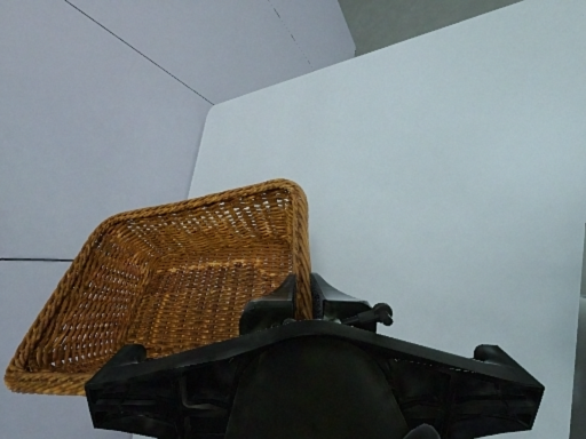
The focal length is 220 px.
In this photo, does the spot at (181, 5) lie less than 300 mm from the point the shot was taken from?
(a) Yes
(b) No
Answer: (b)
How far apart are the brown wicker basket located at (36, 374) and the spot at (39, 389) in real space, point to point?
Answer: 19 mm
Distance, the spot at (480, 36) to the spot at (181, 5)?
(a) 304 mm
(b) 568 mm
Answer: (b)
Along the viewing direction, how far away is the brown wicker basket located at (36, 374)?
(a) 343 mm
(b) 184 mm
Answer: (b)
Can you tell me whether the spot at (39, 389) or the spot at (480, 36) is closer to the camera?
(a) the spot at (39, 389)
(b) the spot at (480, 36)
Answer: (a)
Which is closer to the camera if you compare the spot at (460, 213) and the spot at (187, 46)?
(a) the spot at (187, 46)
(b) the spot at (460, 213)
Answer: (b)
Can you tell how far the spot at (89, 263) is from the camera?
(a) 264 mm
(b) 158 mm
Answer: (a)
Tell me how far into the scene the spot at (440, 343) sits, measured from the camera.
(a) 132 mm
(b) 207 mm
(c) 508 mm
(d) 324 mm
Answer: (b)
